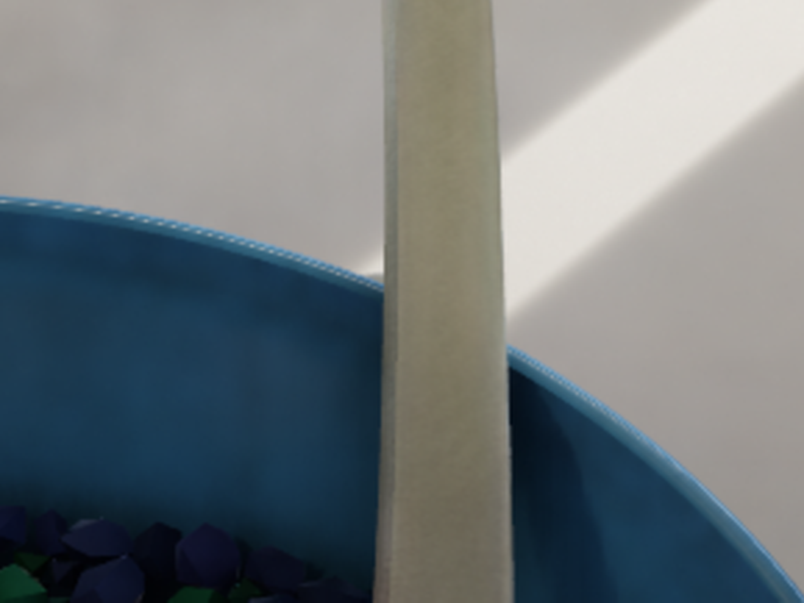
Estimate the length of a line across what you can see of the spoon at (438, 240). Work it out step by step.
Physical size ≈ 1.1 cm
Opposite edges: (383, 240), (503, 240)
Apparent size = 503 − 383 = 120 px
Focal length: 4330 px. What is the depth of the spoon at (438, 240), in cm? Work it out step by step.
Depth = focal length × physical size / apparent size = 4330 × 1.1 / 120 = 39.7 cm
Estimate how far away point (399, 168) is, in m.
0.38
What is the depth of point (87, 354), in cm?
39.4
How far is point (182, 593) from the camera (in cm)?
38.8
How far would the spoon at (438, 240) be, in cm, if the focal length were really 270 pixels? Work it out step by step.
Depth = focal length × physical size / apparent size = 270 × 1.1 / 120 = 2.5 cm
